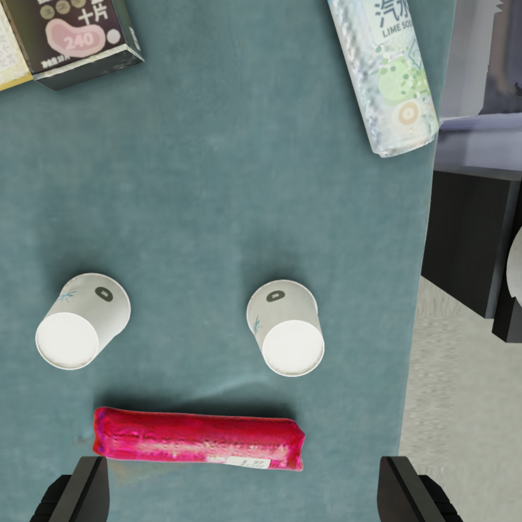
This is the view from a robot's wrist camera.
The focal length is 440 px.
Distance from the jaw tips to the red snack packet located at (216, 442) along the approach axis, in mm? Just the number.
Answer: 260
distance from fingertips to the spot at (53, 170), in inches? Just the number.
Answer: 13.8
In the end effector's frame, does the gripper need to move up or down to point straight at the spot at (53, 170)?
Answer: up
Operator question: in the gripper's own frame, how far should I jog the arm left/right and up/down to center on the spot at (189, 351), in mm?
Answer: 47 to the left, then 96 down
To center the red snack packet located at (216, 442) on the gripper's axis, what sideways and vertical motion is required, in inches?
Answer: 0.7 to the left, then 6.9 down
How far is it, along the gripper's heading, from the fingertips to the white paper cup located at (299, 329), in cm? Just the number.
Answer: 22.3
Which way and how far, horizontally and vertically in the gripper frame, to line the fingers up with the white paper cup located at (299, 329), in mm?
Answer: 53 to the right, then 41 down
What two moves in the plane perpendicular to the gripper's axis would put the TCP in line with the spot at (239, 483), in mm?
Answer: 6 to the right, then 261 down
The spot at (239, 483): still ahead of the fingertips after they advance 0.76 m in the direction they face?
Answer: no
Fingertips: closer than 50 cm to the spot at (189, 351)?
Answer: yes
